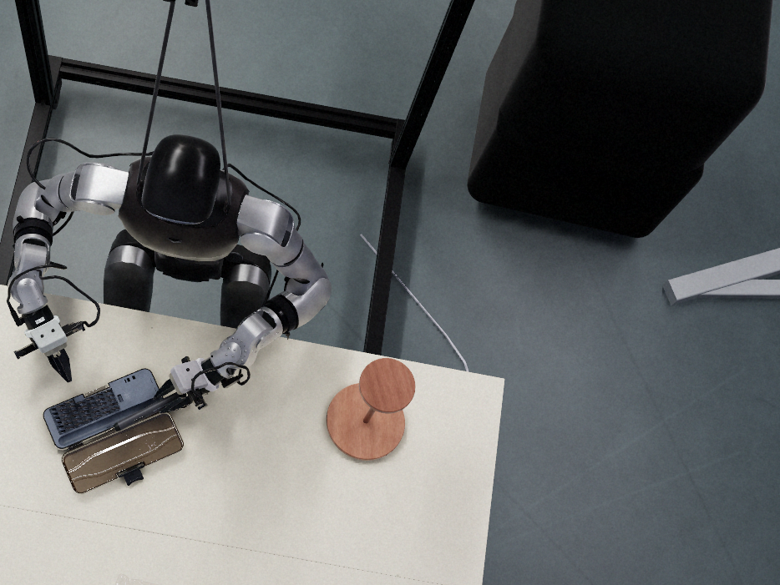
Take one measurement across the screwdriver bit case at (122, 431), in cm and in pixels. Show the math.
True size: about 20.4 cm
Endpoints: (61, 457), (169, 412)
Apparent size = sqrt((169 - 61)^2 + (457 - 412)^2) = 117 px
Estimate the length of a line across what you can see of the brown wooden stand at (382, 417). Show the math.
True size: about 13.3 cm
Endpoints: (350, 385), (402, 437)
Apparent size = sqrt((402 - 350)^2 + (437 - 385)^2) = 74 px
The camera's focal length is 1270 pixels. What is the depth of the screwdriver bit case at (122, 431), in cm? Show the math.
Distance from the camera = focal length * true size / apparent size = 1270 * 20.4 / 117 = 221.4 cm
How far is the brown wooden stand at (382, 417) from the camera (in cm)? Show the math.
Distance from the camera = focal length * true size / apparent size = 1270 * 13.3 / 74 = 228.3 cm
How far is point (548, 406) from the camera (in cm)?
319.3
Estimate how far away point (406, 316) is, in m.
3.236
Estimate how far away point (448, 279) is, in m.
3.282
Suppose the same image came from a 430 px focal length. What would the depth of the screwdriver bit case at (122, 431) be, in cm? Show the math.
Distance from the camera = focal length * true size / apparent size = 430 * 20.4 / 117 = 75.0 cm
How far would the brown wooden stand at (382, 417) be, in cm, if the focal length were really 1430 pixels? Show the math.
Distance from the camera = focal length * true size / apparent size = 1430 * 13.3 / 74 = 257.0 cm
